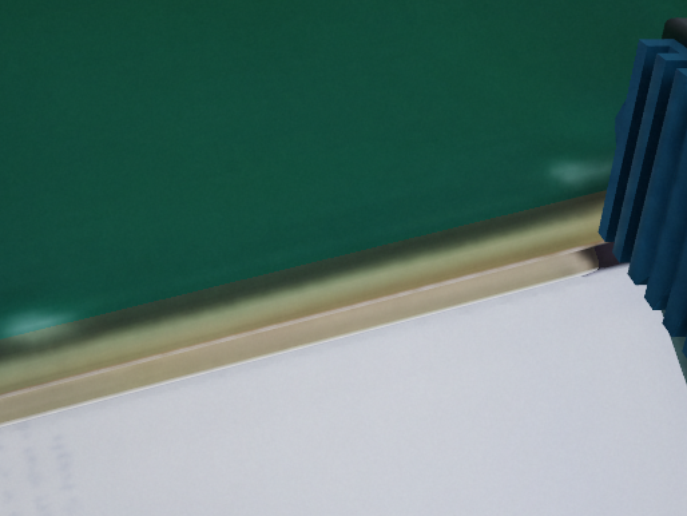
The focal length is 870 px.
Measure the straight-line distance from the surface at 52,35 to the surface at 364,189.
Best guess: 3.8 in.
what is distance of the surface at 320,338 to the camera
Around 9.6 in.
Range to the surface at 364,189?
It's roughly 9.4 in from the lens.
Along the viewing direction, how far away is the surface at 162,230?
It's roughly 9.0 in from the lens.
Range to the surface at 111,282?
Estimated at 8.8 in.
